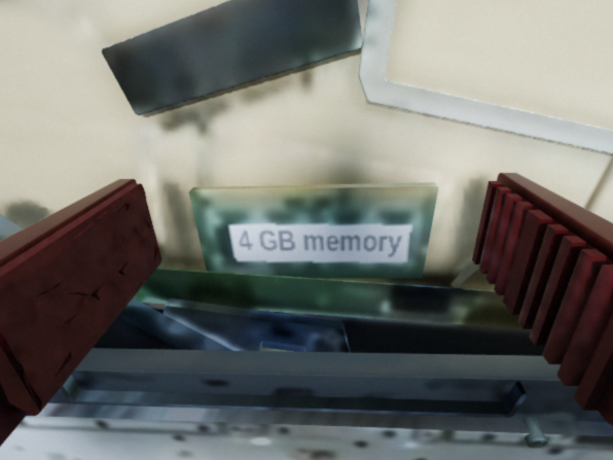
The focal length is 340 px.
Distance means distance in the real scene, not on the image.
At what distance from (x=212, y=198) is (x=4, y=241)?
4.8 cm

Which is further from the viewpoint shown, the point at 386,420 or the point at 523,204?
the point at 386,420

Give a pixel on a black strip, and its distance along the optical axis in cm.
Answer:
(323, 15), 7.5 cm

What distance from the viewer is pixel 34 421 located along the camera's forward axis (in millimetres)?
101

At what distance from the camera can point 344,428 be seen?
0.094 metres

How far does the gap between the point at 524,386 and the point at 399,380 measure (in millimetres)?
32

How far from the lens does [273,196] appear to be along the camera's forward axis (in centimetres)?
9.4

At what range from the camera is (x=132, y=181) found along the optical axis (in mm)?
79

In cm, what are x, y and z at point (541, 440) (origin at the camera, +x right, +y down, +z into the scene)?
(6.3, 5.6, 8.9)

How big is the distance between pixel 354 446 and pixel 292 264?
55 millimetres

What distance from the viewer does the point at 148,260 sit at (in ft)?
0.261

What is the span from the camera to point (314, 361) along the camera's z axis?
8.2 cm

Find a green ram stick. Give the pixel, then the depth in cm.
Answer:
[343,214], 9.6 cm

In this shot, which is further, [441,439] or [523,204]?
[441,439]

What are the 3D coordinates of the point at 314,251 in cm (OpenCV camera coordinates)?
(0.2, 0.6, 10.1)

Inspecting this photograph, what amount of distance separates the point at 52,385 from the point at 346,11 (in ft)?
0.289

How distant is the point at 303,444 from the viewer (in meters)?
0.100

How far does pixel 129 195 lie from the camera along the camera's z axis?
73 mm
